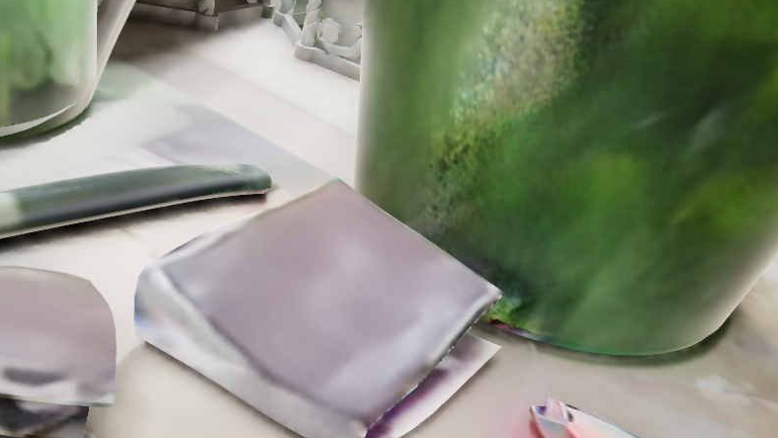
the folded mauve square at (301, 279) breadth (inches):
2.1
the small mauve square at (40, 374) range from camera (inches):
3.9
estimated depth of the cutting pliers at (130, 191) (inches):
6.5
